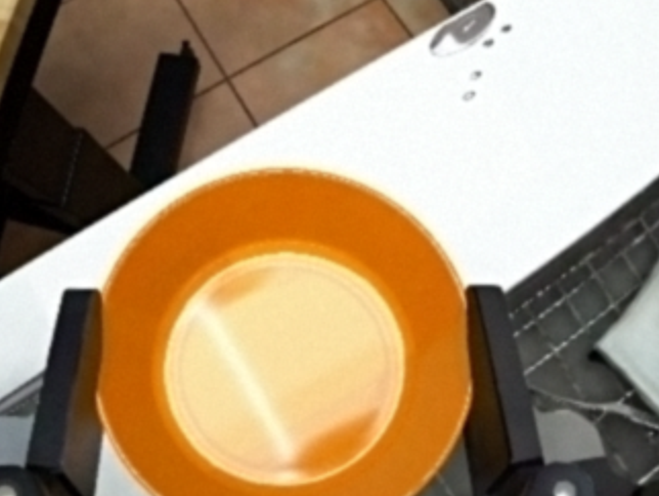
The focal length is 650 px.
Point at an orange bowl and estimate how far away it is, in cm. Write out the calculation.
Position in the image: (211, 376)
Edges: (102, 356), (468, 356)
Span in pixels = 468 - 102 = 366 px
True span ≈ 7.3 cm
Depth = focal length × true span / span in pixels = 650 × 7.3 / 366 = 13.0 cm
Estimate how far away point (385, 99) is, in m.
0.22
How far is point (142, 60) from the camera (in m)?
1.26
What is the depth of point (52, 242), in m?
1.16
